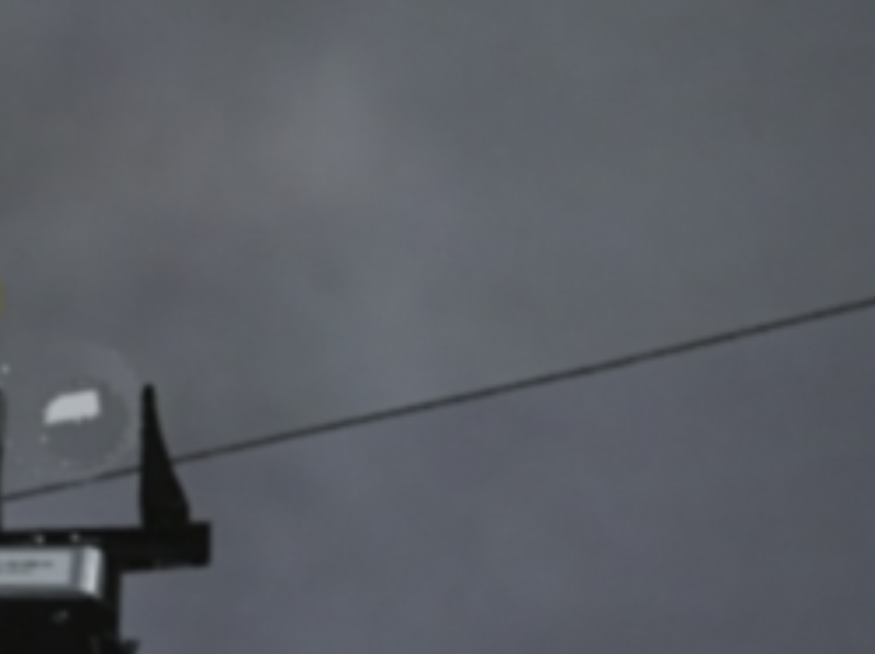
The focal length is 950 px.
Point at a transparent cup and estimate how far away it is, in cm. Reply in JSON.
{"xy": [96, 403], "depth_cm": 56.4}
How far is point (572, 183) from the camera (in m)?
0.703
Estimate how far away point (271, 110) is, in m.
0.716
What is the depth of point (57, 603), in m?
0.376
